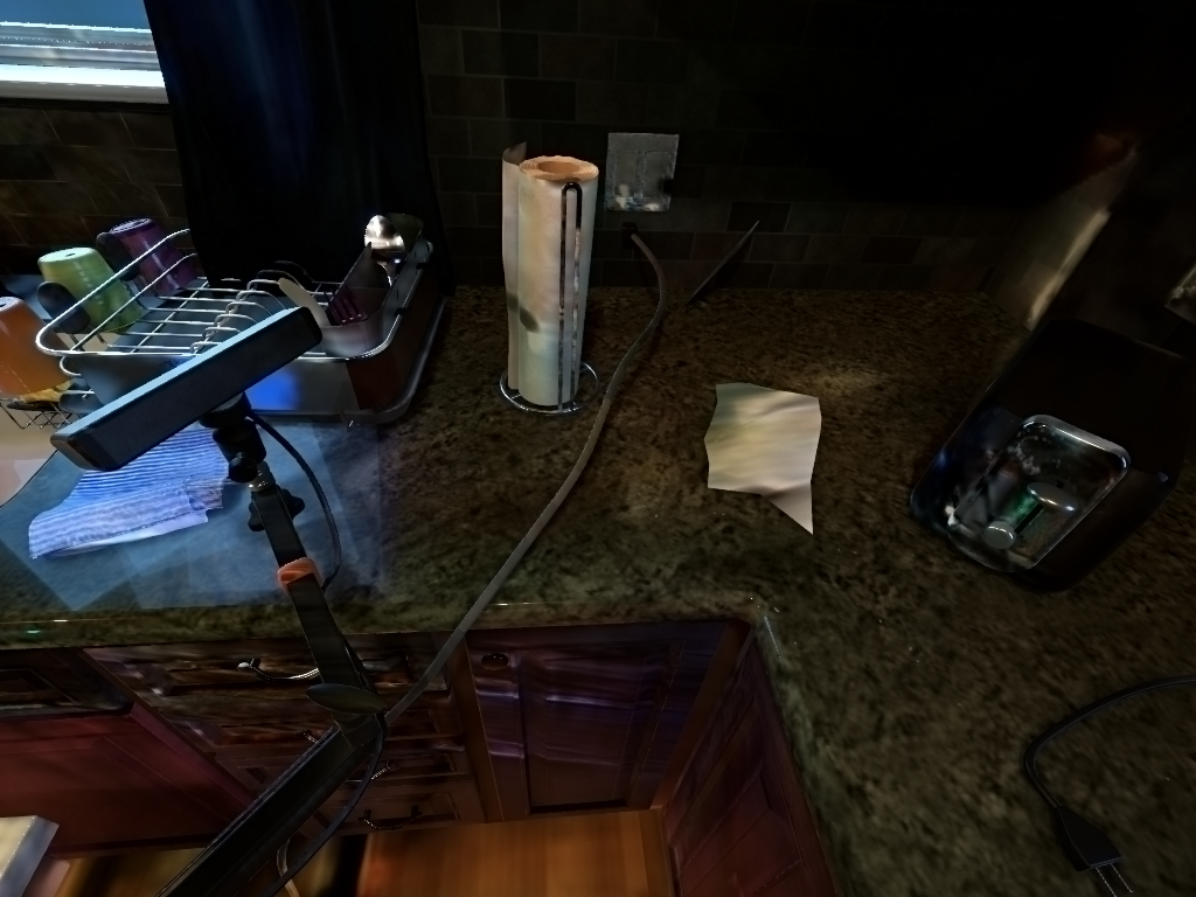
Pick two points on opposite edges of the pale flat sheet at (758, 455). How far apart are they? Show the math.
Real size ≈ 12.5 cm
Edges: (706, 452), (814, 460)
Size in pixels = √((814 - 706)² + (460 - 452)²) = 108 px
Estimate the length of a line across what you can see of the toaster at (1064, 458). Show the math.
Real size ≈ 29.3 cm
Edges: (985, 565), (1151, 344)
Size in pixels = √((1151 - 985)² + (565 - 344)²) = 276 px
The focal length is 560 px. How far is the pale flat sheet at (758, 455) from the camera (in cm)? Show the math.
Depth = focal length · real size / size in pixels = 560 · 12.5 / 108 = 64.8 cm
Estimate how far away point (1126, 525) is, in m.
0.473
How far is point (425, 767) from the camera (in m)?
0.819
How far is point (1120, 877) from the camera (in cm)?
37.4
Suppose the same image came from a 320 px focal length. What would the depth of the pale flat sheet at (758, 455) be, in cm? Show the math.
Depth = focal length · real size / size in pixels = 320 · 12.5 / 108 = 37.0 cm
